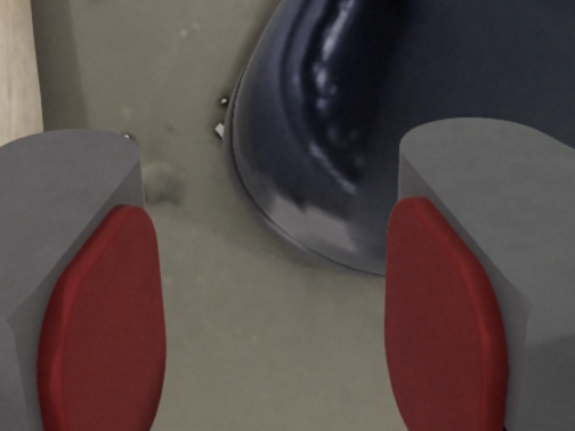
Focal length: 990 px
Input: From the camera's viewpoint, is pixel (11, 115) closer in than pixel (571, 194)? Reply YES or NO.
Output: NO
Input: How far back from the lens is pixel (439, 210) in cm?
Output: 10.9 cm
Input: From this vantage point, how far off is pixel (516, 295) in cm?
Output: 9.2 cm
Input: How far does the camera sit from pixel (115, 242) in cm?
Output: 10.7 cm
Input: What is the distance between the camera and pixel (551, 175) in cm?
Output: 11.3 cm
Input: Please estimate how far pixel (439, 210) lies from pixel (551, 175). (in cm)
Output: 1.5 cm
